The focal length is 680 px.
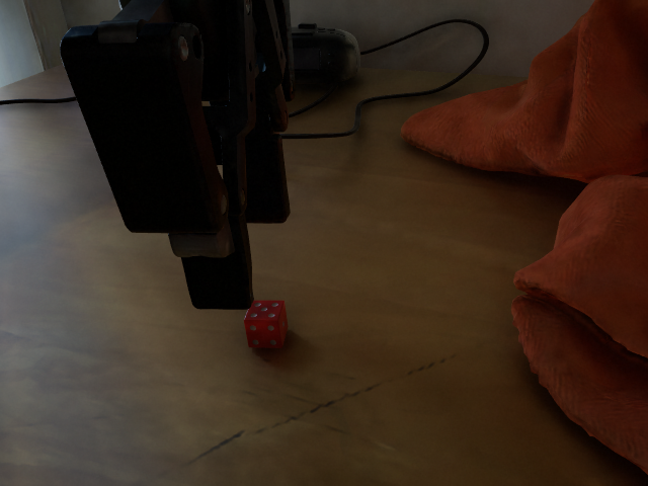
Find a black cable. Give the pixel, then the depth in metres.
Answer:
(485, 43), 0.537 metres

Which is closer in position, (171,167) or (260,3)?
(171,167)

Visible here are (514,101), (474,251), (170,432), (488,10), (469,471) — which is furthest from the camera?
(488,10)

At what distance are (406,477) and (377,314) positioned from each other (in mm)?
88

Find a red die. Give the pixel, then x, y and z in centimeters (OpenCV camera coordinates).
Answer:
(272,332), at (-2.0, 3.6, 27.1)

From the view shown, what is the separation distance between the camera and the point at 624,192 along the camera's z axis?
0.809 feet

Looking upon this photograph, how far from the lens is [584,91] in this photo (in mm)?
325

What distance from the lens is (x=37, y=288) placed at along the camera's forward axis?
0.33 metres

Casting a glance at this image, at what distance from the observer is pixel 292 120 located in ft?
1.67

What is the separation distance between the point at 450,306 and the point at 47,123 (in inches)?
15.92

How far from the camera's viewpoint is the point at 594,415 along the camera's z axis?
0.714 ft

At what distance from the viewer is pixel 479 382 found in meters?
0.25

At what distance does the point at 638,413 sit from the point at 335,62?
1.352ft

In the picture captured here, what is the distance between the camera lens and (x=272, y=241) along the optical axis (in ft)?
1.16

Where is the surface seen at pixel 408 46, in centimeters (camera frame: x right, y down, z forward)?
(7.7, -18.0, 61.5)

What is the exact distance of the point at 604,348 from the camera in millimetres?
243

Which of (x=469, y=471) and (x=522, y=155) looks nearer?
(x=469, y=471)

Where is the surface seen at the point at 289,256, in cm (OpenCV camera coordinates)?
(-1.7, 0.7, 33.8)

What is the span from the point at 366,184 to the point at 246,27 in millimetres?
210
